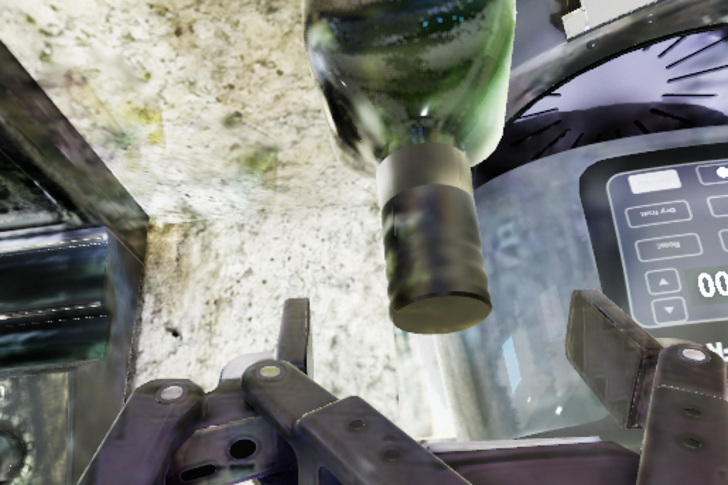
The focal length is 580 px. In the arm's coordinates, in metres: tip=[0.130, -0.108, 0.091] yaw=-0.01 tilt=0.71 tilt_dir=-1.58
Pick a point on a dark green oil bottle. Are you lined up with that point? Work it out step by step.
Dark green oil bottle: pixel (406, 54)
Spot straight below the gripper: (426, 235)
Offset right in the image ~ -0.005 m
Offset up in the image ~ 0.026 m
Image right, in the arm's axes = (cos(yaw), sin(yaw)) = (cos(-0.01), sin(-0.01)) = (1.000, -0.010)
Image up, in the arm's axes = (-sin(yaw), cos(yaw)) = (0.010, 1.000)
Move = offset right * image right + offset up * image up = -0.005 * (1.000, -0.010) + 0.026 * (0.010, 1.000) = (-0.005, 0.026) m
Target = tip + move = (0.130, -0.108) + (-0.005, 0.026) = (0.125, -0.082) m
Length of the move = sqrt((-0.005)**2 + 0.026**2) = 0.026 m
Lined up (within 0.02 m)? 0.026 >= 0.02, so no
